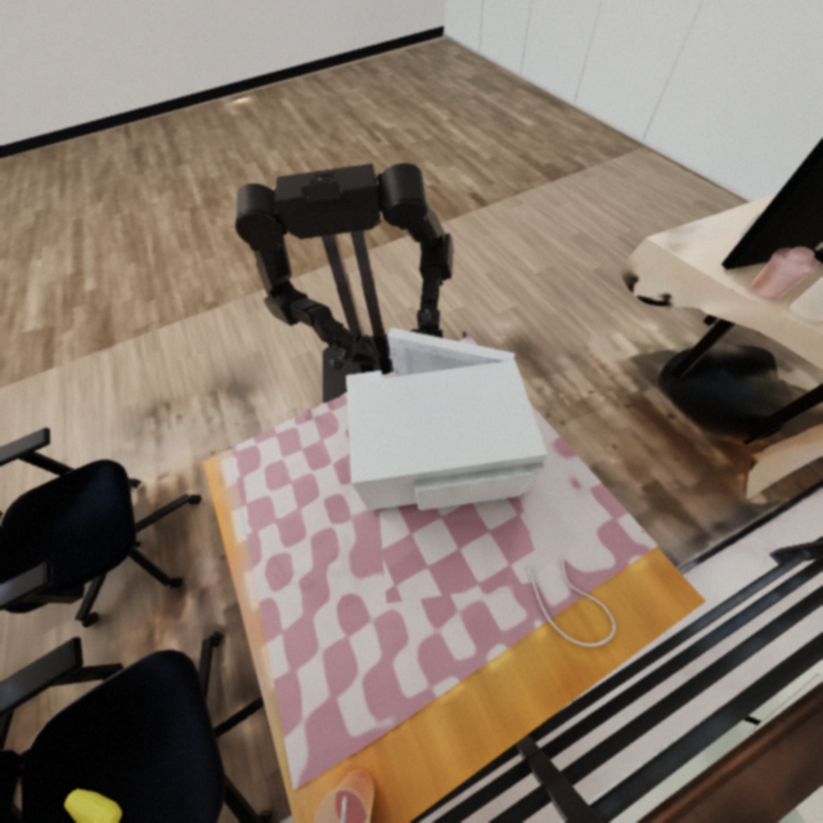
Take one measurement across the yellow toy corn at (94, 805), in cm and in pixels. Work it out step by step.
Actual size ≈ 13.1 cm
Opposite edges: (64, 805), (117, 805)
Size in the image = 117 - 64 = 53 px
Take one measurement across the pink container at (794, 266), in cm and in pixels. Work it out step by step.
Actual size ≈ 13.0 cm
Opposite edges: (771, 256), (793, 286)
Size in the image = √((793 - 771)² + (286 - 256)²) = 37 px
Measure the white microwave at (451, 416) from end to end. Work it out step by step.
Actual size ≈ 44.8 cm
Opposite edges: (348, 421), (533, 413)
Size in the image = √((533 - 348)² + (421 - 413)²) = 185 px
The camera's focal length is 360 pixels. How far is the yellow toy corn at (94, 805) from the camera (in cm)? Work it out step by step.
Depth = focal length × actual size / size in the image = 360 × 13.1 / 53 = 89.0 cm
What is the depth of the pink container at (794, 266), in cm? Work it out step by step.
Depth = focal length × actual size / size in the image = 360 × 13.0 / 37 = 126.5 cm
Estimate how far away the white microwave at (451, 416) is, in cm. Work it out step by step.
Depth = focal length × actual size / size in the image = 360 × 44.8 / 185 = 87.2 cm
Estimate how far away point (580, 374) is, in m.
2.10
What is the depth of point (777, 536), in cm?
155.2
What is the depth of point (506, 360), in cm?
94.3
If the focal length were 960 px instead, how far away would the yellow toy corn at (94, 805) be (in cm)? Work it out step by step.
Depth = focal length × actual size / size in the image = 960 × 13.1 / 53 = 237.3 cm
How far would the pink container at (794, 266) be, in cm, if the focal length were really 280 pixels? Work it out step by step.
Depth = focal length × actual size / size in the image = 280 × 13.0 / 37 = 98.4 cm
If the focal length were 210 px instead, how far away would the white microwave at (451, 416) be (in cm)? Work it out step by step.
Depth = focal length × actual size / size in the image = 210 × 44.8 / 185 = 50.9 cm
